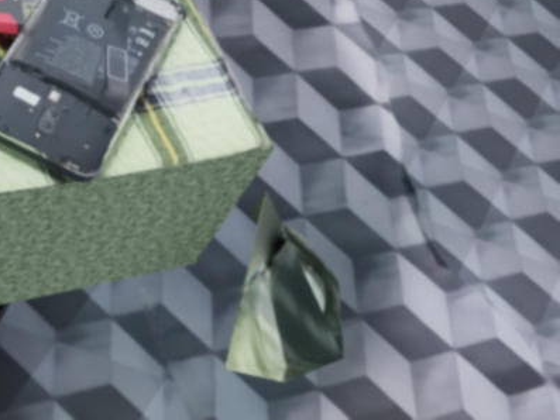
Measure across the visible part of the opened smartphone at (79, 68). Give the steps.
Real span ≈ 7.6 cm
Endpoints: (18, 35), (137, 100)
Span in the image = √((137 − 18)² + (100 − 35)²) = 136 px
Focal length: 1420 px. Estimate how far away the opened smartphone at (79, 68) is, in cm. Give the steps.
Depth = focal length × real span ÷ span in the image = 1420 × 7.6 ÷ 136 = 79.4 cm
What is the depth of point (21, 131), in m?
0.750
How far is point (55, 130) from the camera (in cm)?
75.8
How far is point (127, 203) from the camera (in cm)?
79.3
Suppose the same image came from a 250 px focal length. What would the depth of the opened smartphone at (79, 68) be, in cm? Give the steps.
Depth = focal length × real span ÷ span in the image = 250 × 7.6 ÷ 136 = 14.0 cm
